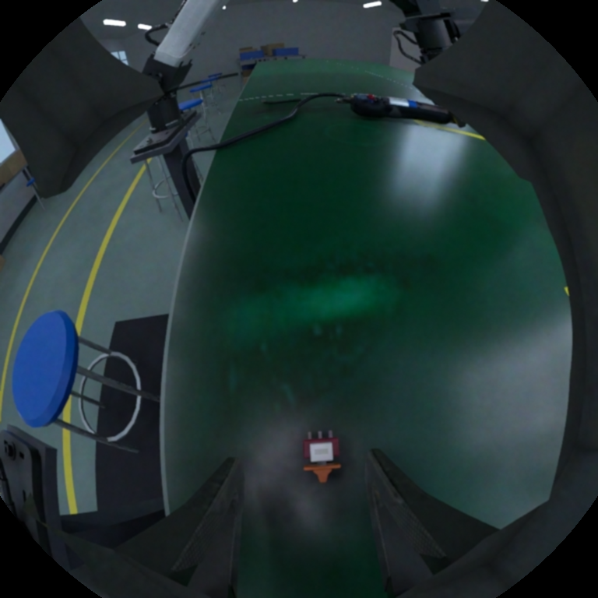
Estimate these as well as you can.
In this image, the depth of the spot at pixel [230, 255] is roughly 159 mm.
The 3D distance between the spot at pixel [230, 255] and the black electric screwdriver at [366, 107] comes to 333 mm.
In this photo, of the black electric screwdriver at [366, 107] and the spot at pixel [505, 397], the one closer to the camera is the spot at pixel [505, 397].
